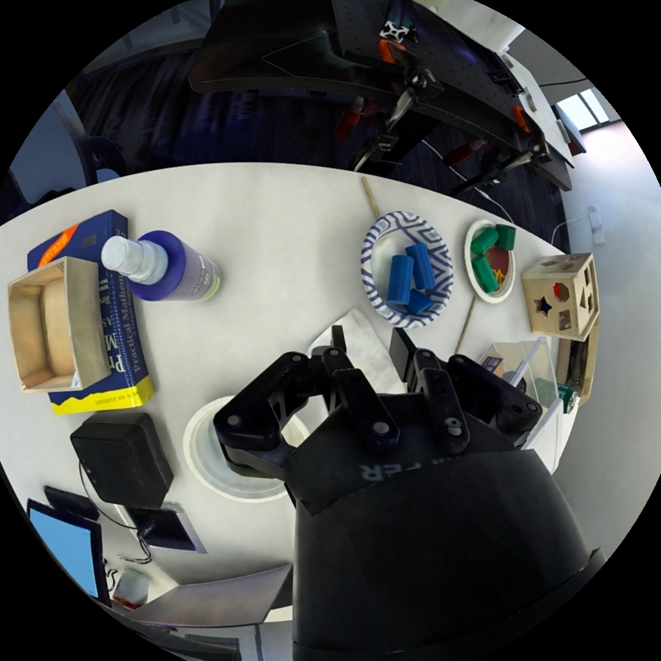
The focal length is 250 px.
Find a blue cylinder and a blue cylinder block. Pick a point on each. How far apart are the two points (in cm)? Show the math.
Blue cylinder: pixel (421, 281), depth: about 31.0 cm
Blue cylinder block: pixel (396, 285), depth: about 29.4 cm
Offset in the image plane: about 4.1 cm
Depth offset = 31.0 - 29.4 = 1.6 cm
Distance = sqrt(offset in the image plane^2 + depth offset^2) = sqrt(4.1^2 + 1.6^2) = 4.4 cm
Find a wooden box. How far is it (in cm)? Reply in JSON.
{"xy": [72, 334], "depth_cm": 14.4}
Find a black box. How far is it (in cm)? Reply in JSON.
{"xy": [133, 470], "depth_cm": 20.0}
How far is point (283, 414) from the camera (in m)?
0.103
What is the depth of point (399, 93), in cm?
15.6
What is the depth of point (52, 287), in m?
0.167
